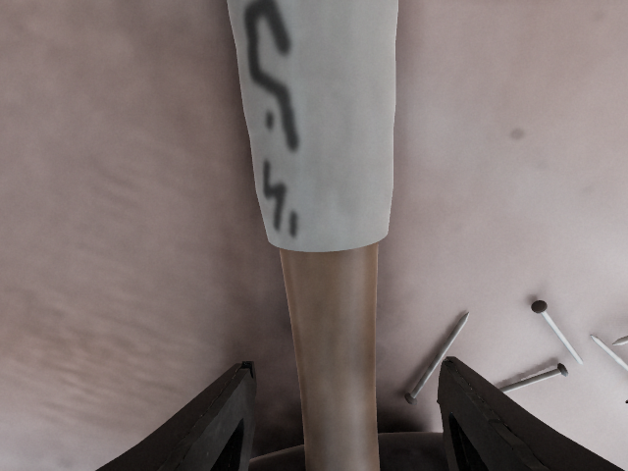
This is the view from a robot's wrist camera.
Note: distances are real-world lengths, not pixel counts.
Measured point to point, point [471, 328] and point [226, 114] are 3.8 in apart.
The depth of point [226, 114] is 3.2 in.
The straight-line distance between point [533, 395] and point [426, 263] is 3.0 in.
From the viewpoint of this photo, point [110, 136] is 3.2 in away.
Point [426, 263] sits 3.9 in from the camera.
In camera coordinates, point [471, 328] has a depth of 4.3 in.
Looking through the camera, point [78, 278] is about 3.8 in away.
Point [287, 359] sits 4.4 in from the camera.
